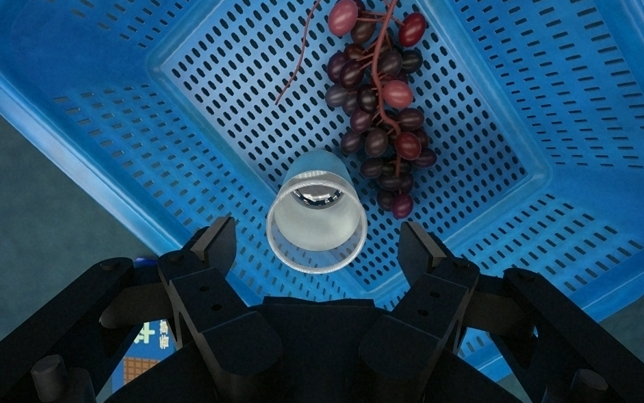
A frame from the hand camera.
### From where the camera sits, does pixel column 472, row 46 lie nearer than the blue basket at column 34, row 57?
No.

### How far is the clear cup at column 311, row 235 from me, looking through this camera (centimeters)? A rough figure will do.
Roughly 21 centimeters.

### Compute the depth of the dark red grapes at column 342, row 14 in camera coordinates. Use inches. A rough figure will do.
Roughly 7 inches.

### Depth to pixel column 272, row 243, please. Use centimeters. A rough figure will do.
Roughly 16 centimeters.

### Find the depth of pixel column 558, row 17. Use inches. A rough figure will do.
Roughly 6 inches.

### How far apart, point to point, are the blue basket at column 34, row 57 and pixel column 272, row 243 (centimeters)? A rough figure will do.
Roughly 16 centimeters.

